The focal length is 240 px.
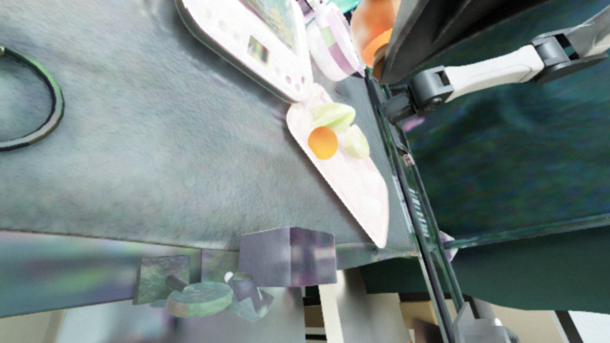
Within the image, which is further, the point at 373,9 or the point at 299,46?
the point at 299,46

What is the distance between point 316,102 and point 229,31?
0.17 meters

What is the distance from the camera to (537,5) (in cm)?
10.9

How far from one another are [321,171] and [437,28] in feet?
0.55

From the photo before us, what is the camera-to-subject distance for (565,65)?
51.0cm

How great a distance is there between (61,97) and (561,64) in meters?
0.79

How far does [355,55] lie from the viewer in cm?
45.7

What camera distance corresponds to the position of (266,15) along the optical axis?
0.25 m

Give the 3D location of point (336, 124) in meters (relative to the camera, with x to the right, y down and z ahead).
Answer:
(0.040, -0.061, 0.304)

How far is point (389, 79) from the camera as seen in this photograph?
159mm

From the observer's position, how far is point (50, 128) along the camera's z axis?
106 mm

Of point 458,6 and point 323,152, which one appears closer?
point 458,6

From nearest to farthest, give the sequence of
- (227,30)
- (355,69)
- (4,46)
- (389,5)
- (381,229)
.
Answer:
(4,46)
(389,5)
(227,30)
(381,229)
(355,69)

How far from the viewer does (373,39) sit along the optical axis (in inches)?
5.95

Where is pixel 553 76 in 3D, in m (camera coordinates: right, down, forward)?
(0.553, -0.214, 0.542)

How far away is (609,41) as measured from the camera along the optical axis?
49.0 centimetres

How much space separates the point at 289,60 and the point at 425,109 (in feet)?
1.41

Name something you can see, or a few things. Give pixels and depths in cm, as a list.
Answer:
- dark ring [42,132]: 10.3 cm
